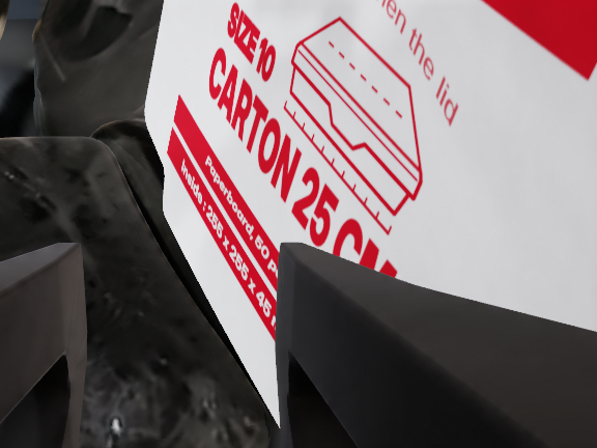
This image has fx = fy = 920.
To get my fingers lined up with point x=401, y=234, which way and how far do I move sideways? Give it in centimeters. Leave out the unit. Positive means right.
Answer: +8.0
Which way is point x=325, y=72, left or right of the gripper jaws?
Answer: right
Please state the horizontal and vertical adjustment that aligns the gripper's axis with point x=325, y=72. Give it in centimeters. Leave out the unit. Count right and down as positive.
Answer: [+5.6, +6.0]
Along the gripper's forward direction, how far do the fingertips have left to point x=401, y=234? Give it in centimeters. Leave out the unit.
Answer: 22.4
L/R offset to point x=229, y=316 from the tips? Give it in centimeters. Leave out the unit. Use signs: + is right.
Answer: +1.9
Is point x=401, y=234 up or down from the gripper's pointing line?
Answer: down
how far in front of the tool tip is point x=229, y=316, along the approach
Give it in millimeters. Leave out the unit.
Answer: 333
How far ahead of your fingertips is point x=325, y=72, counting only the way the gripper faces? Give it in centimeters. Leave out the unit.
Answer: 28.8
